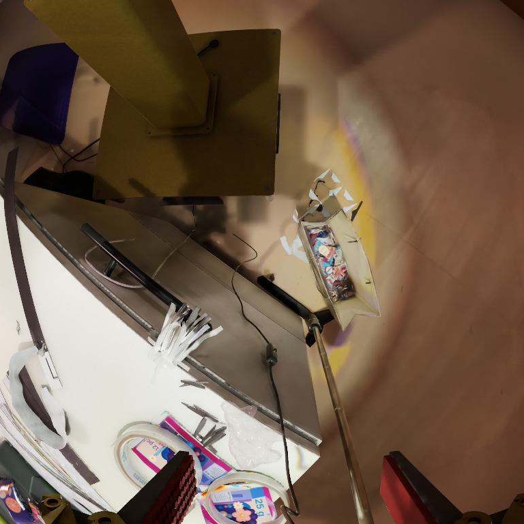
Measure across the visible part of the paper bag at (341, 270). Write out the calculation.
True size ≈ 24.2 cm
Opposite edges: (324, 218), (356, 314)
Apparent size = √((356 − 324)² + (314 − 218)²) = 101 px
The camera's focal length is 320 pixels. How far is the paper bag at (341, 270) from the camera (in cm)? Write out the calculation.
Depth = focal length × true size ÷ apparent size = 320 × 24.2 ÷ 101 = 76.7 cm
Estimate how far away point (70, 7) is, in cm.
25.4
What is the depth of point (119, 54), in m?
0.390
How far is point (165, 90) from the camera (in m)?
0.533
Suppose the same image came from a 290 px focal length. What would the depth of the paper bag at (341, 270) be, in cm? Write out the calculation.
Depth = focal length × true size ÷ apparent size = 290 × 24.2 ÷ 101 = 69.5 cm
